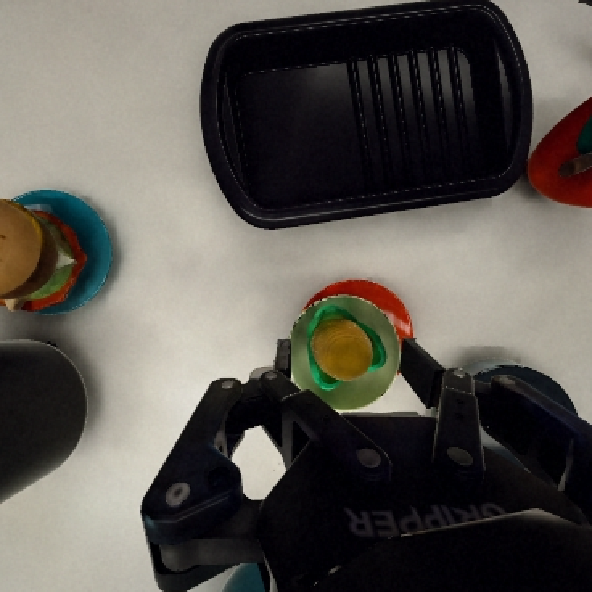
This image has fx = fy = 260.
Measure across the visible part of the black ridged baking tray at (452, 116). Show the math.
Real size ≈ 25.3 cm
Opposite edges: (202, 133), (532, 91)
Size in the image = √((532 - 202)² + (133 - 91)²) = 333 px
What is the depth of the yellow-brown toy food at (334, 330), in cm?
15.3
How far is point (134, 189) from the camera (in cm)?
21.9
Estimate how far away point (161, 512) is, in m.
0.060
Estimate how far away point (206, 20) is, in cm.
21.9
